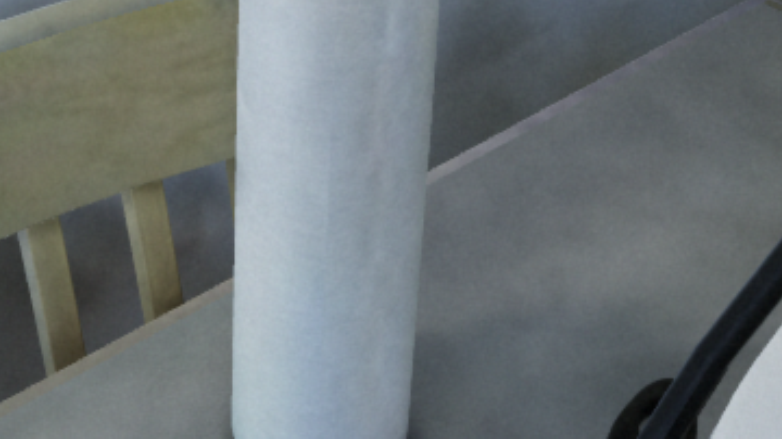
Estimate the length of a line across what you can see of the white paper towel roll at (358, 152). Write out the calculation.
True size: about 8.1 cm
Opposite edges: (236, 151), (427, 154)
Size in pixels = sqrt((427 - 236)^2 + (154 - 151)^2) = 191 px
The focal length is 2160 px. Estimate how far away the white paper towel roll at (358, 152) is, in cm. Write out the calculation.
Depth = focal length * true size / size in pixels = 2160 * 8.1 / 191 = 91.6 cm
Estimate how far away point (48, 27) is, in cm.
107.2
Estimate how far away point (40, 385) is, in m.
1.061
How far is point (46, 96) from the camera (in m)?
1.077
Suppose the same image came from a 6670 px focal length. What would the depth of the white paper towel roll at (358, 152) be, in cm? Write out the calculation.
Depth = focal length * true size / size in pixels = 6670 * 8.1 / 191 = 282.9 cm
